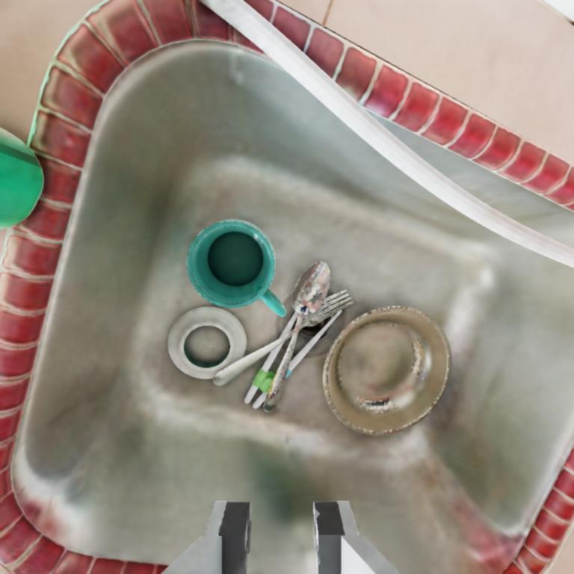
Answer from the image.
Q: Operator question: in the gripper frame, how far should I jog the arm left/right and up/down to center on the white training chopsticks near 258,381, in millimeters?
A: It's 31 millimeters left and 20 millimeters down.
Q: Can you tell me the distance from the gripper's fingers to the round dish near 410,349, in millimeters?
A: It measures 290 millimeters.
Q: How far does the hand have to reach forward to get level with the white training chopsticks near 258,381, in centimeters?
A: About 20.3 centimeters.
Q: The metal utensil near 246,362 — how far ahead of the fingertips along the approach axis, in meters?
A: Still 0.200 meters.
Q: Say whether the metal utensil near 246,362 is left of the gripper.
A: Yep
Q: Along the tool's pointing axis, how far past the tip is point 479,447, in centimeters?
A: 17.8 centimeters.
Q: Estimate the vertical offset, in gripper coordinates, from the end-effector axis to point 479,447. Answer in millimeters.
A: Move the gripper 83 millimeters down.
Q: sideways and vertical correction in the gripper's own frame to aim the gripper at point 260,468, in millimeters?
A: Move 26 millimeters left and 102 millimeters down.
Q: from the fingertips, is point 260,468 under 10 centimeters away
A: Nope
